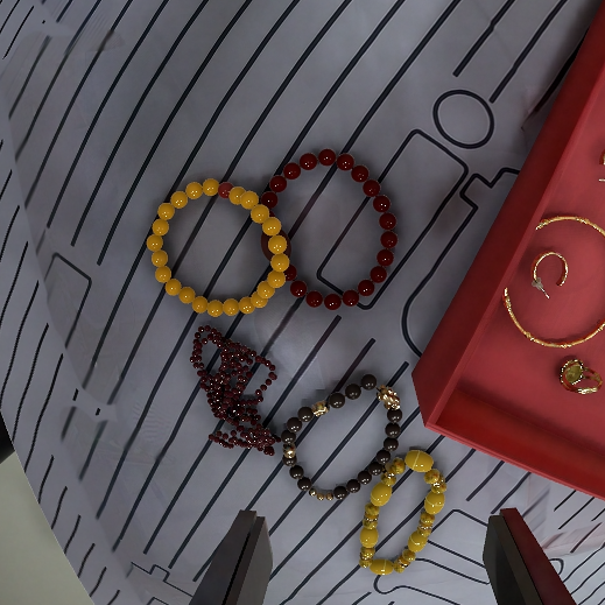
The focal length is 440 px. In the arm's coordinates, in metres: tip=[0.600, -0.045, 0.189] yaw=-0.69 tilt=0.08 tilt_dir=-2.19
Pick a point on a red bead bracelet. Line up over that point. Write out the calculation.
Red bead bracelet: pixel (301, 287)
Spot straight below the gripper: (371, 370)
Gap right in the picture ≈ -0.030 m
Gap up in the picture ≈ 0.040 m
Picture right, in the arm's axes = (cos(yaw), sin(yaw)) = (cos(-0.69), sin(-0.69)) = (0.771, -0.637)
Picture up, in the arm's axes = (-sin(yaw), cos(yaw)) = (0.637, 0.771)
Move = gap right × picture right + gap up × picture up = -0.030 × (0.771, -0.637) + 0.040 × (0.637, 0.771) = (0.002, 0.050) m
New position = tip + move = (0.600, -0.045) + (0.002, 0.050) = (0.602, 0.005) m
Length of the move = √(0.002² + 0.050²) = 0.050 m
Lined up to begin with (within 0.02 m)? 0.050 ≥ 0.02, so no
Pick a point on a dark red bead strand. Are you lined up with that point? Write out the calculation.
Dark red bead strand: pixel (218, 379)
Spot straight below the gripper: (371, 370)
Gap right in the picture ≈ -0.071 m
Gap up in the picture ≈ -0.002 m
Picture right, in the arm's axes = (cos(yaw), sin(yaw)) = (cos(-0.69), sin(-0.69)) = (0.771, -0.637)
Picture up, in the arm's axes = (-sin(yaw), cos(yaw)) = (0.637, 0.771)
Move = gap right × picture right + gap up × picture up = -0.071 × (0.771, -0.637) + (-0.002) × (0.637, 0.771) = (-0.056, 0.044) m
New position = tip + move = (0.600, -0.045) + (-0.056, 0.044) = (0.544, -0.001) m
Length of the move = √((-0.056)² + 0.044²) = 0.071 m
Lined up (within 0.02 m)? 0.071 ≥ 0.02, so no
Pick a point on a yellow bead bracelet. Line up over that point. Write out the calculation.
Yellow bead bracelet: pixel (265, 293)
Spot straight below the gripper: (371, 370)
Gap right in the picture ≈ -0.045 m
Gap up in the picture ≈ 0.038 m
Picture right, in the arm's axes = (cos(yaw), sin(yaw)) = (cos(-0.69), sin(-0.69)) = (0.771, -0.637)
Picture up, in the arm's axes = (-sin(yaw), cos(yaw)) = (0.637, 0.771)
Move = gap right × picture right + gap up × picture up = -0.045 × (0.771, -0.637) + 0.038 × (0.637, 0.771) = (-0.010, 0.058) m
New position = tip + move = (0.600, -0.045) + (-0.010, 0.058) = (0.590, 0.013) m
Length of the move = √((-0.010)² + 0.058²) = 0.059 m
Lined up to begin with (within 0.02 m)? 0.059 ≥ 0.02, so no
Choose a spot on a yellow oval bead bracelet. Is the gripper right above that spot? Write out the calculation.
Yellow oval bead bracelet: pixel (433, 475)
Spot straight below the gripper: (371, 370)
Gap right in the picture ≈ 0.030 m
Gap up in the picture ≈ -0.052 m
Picture right, in the arm's axes = (cos(yaw), sin(yaw)) = (cos(-0.69), sin(-0.69)) = (0.771, -0.637)
Picture up, in the arm's axes = (-sin(yaw), cos(yaw)) = (0.637, 0.771)
Move = gap right × picture right + gap up × picture up = 0.030 × (0.771, -0.637) + (-0.052) × (0.637, 0.771) = (-0.010, -0.059) m
New position = tip + move = (0.600, -0.045) + (-0.010, -0.059) = (0.590, -0.104) m
Length of the move = √((-0.010)² + (-0.059)²) = 0.060 m
Lined up (within 0.02 m)? 0.060 ≥ 0.02, so no
